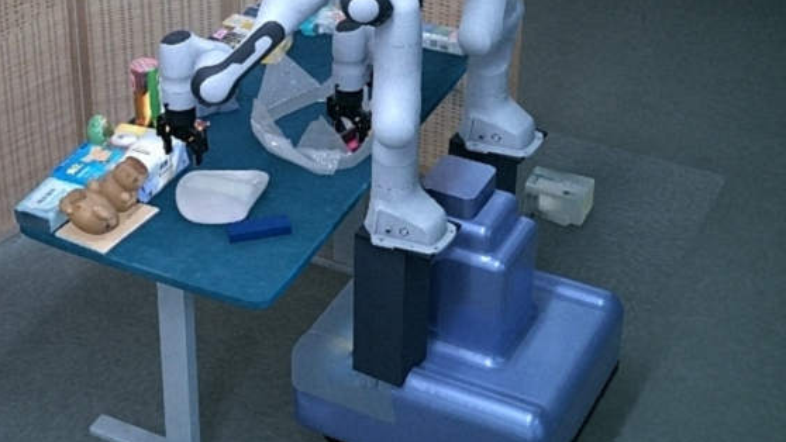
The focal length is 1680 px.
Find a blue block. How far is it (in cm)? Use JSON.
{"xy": [234, 231], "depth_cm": 406.7}
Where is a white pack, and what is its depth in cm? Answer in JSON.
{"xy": [195, 196], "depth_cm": 417.8}
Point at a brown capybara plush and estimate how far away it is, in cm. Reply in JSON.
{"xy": [123, 190], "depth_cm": 411.7}
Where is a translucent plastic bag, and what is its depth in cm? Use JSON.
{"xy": [328, 147], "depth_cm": 431.0}
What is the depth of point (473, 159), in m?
4.44
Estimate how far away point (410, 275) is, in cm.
411.0
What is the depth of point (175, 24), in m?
5.42
